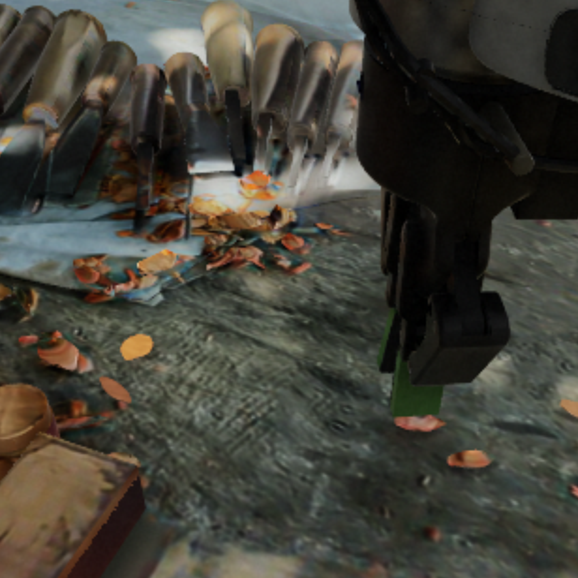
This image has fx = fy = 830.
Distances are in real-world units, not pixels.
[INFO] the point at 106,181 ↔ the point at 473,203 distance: 407mm.
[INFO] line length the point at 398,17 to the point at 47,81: 500mm.
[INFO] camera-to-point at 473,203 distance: 298mm.
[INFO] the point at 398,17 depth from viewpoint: 264mm.
